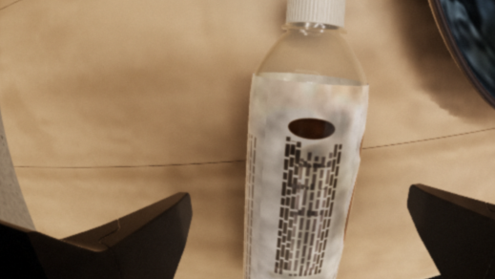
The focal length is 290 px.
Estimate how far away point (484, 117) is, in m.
0.197
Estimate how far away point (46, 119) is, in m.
0.189
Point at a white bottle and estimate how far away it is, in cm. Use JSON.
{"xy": [290, 203], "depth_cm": 13.6}
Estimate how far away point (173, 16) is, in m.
0.179
